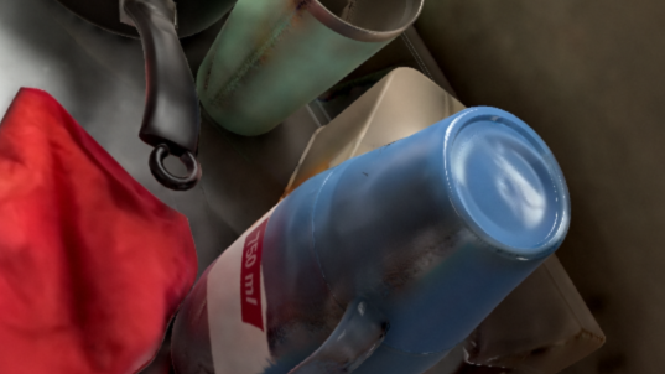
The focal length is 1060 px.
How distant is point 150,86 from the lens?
526mm

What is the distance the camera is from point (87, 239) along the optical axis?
1.843ft

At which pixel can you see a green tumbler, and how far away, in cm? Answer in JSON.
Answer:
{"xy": [332, 9], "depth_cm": 65.1}

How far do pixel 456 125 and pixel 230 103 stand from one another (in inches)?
9.67

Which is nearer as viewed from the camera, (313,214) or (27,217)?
(313,214)

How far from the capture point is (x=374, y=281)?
1.444ft

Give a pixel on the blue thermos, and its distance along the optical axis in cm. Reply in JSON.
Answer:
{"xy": [264, 291], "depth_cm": 48.8}

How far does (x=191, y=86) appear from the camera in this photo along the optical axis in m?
0.539

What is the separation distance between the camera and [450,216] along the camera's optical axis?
409mm

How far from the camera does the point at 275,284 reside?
1.575 ft

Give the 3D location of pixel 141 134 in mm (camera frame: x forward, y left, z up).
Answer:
(504, 90, 25)

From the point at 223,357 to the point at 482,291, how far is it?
0.510 feet

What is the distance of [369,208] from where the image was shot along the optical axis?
1.443 feet

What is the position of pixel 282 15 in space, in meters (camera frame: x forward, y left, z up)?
(0.568, 0.026, 0.092)

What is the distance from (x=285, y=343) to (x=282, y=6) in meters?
0.185

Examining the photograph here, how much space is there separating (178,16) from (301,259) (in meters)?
0.229

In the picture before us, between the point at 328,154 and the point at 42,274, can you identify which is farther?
the point at 328,154

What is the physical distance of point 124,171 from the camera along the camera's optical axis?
59.6 cm

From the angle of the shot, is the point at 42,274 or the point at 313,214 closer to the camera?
the point at 313,214
